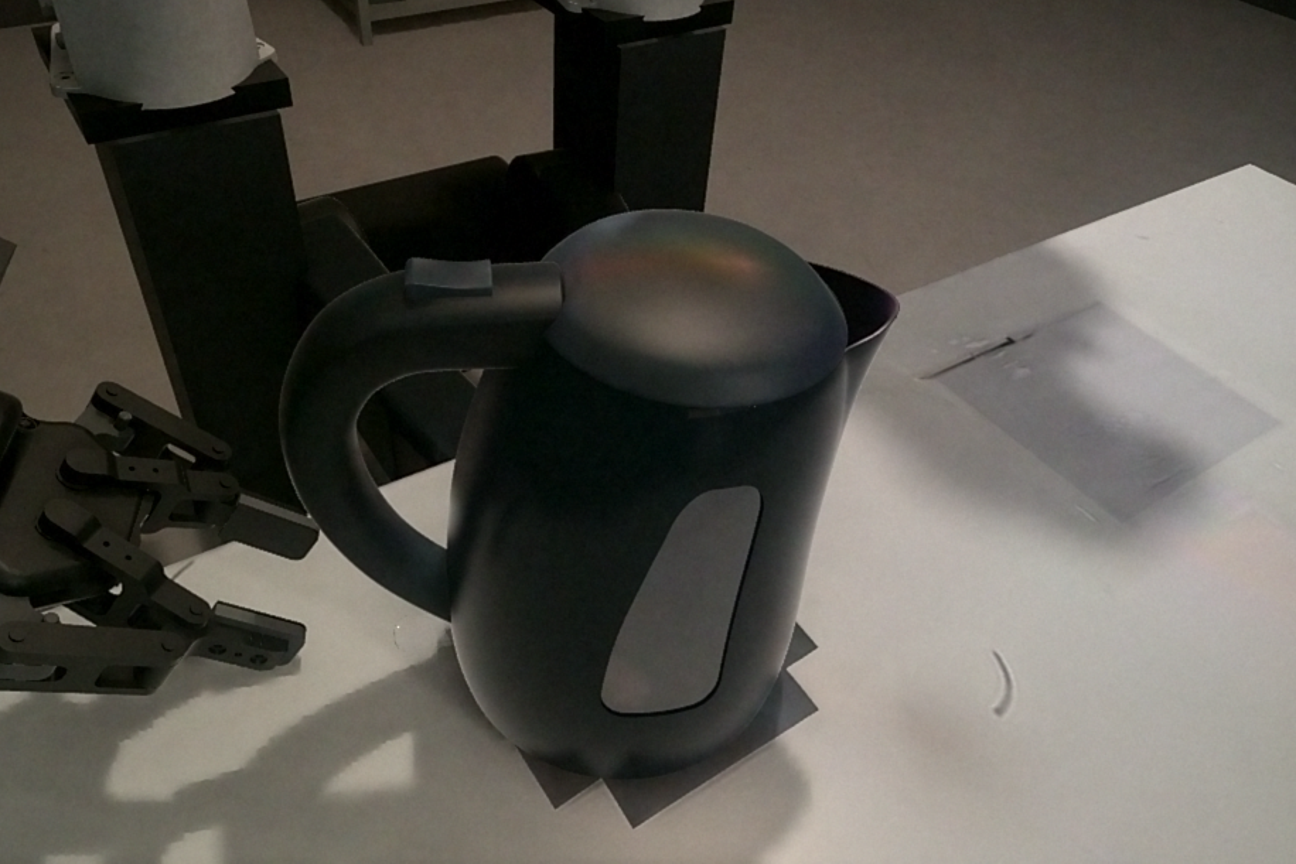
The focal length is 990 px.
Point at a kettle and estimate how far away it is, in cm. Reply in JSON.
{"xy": [652, 389], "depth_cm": 31.3}
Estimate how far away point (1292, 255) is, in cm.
80.2
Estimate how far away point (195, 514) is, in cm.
42.2
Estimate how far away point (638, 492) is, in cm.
32.6
